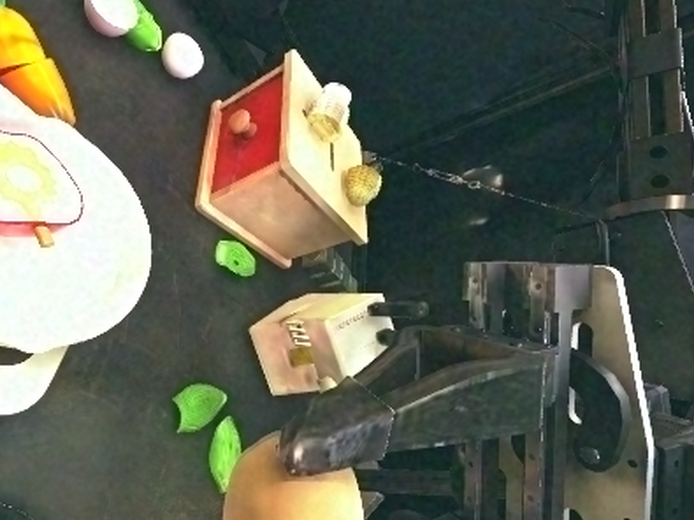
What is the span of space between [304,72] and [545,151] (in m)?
0.434

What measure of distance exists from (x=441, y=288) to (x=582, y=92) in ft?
1.326

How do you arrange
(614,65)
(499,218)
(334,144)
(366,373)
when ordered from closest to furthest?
1. (366,373)
2. (614,65)
3. (334,144)
4. (499,218)

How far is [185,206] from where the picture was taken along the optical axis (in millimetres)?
345

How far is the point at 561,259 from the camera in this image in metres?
0.273

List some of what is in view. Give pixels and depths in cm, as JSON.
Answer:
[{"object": "wooden box", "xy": [267, 127], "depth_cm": 36.5}, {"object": "orange toy carrot", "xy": [0, 36], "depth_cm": 19.9}]

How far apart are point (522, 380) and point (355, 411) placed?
1.88 inches

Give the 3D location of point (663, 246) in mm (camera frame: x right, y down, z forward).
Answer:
(159, -6, 235)

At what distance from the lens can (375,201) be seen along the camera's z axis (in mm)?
789

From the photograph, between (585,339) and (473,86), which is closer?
(585,339)

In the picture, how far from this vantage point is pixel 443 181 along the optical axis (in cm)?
73.0

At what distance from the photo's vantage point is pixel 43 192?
169mm

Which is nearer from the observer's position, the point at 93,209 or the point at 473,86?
the point at 93,209

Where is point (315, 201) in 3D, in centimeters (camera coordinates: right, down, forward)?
(-3.4, -5.3, 35.9)

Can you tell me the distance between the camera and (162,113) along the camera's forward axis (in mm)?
349

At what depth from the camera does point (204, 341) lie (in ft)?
1.062

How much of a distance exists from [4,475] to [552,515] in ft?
0.816

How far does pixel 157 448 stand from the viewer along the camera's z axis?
256 mm
